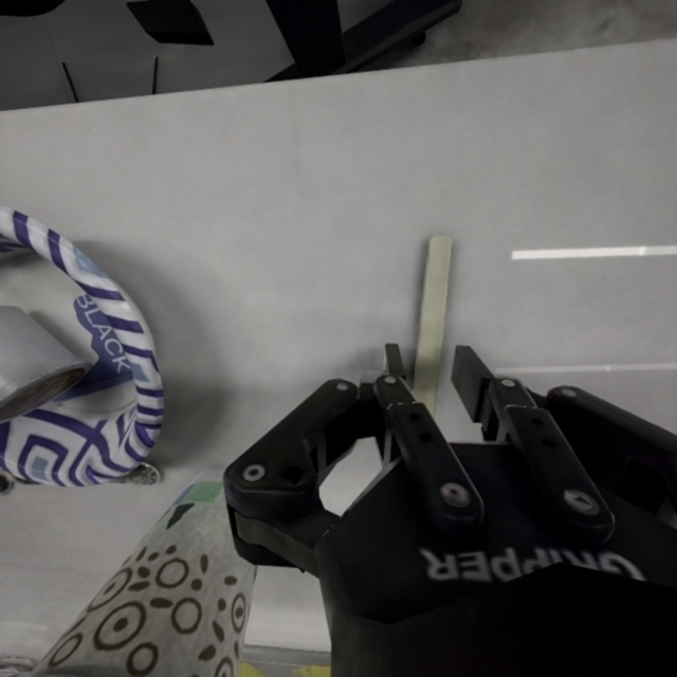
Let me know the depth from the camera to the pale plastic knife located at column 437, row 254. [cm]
Roughly 15.1 cm.

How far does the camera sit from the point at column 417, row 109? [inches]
Roughly 5.3 in.

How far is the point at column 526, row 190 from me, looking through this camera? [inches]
Roughly 5.6 in.

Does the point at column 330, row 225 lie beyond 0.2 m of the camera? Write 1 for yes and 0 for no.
0

